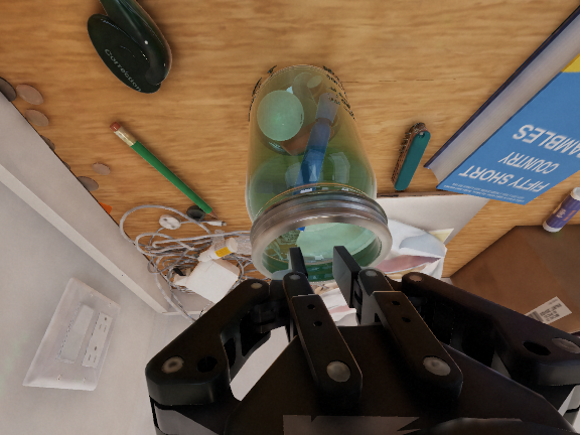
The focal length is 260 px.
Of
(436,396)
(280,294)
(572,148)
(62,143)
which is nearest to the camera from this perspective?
(436,396)

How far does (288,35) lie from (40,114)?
0.814 feet

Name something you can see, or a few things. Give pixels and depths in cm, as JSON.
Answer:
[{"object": "dark green tape dispenser", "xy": [151, 61], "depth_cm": 19.8}, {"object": "green jar", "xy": [299, 147], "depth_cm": 15.1}, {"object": "glue stick", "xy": [575, 198], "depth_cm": 39.3}]

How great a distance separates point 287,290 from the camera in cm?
11.0

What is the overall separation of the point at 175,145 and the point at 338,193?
8.80 inches

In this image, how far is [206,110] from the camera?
9.97 inches

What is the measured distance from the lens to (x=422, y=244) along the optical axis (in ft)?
1.323

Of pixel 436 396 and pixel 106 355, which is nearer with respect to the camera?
pixel 436 396

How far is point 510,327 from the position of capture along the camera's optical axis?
89 mm

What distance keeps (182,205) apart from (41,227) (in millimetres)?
154

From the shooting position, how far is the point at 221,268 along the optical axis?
44.4 centimetres

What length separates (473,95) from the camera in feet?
0.875

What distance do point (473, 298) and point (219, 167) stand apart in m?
0.279

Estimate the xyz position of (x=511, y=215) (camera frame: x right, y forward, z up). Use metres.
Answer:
(0.364, 0.445, 0.003)

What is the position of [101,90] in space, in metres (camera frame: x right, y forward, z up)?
(-0.175, 0.229, 0.118)

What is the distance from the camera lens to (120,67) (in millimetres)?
199

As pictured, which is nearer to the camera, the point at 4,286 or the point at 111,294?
the point at 4,286

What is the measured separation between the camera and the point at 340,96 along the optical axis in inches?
8.04
